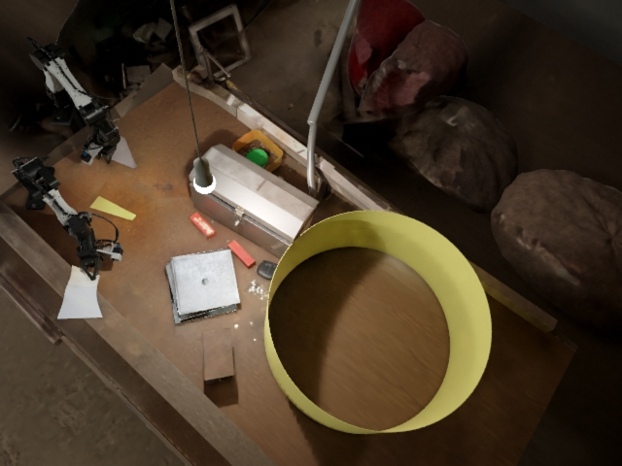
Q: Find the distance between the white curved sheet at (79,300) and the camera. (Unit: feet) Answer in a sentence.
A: From the viewpoint of this photo, the white curved sheet at (79,300) is 5.1 ft away.
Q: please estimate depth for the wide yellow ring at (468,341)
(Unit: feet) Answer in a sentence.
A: In this image, the depth of the wide yellow ring at (468,341) is roughly 5.2 ft.
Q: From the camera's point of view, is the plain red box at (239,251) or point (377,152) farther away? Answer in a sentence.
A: Comparing how far point (377,152) and the plain red box at (239,251) are from the camera, the farther is point (377,152).
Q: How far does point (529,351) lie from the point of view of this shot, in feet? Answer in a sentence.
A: The depth of point (529,351) is 5.8 ft.
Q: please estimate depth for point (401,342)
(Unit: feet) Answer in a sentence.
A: The depth of point (401,342) is 5.7 ft.
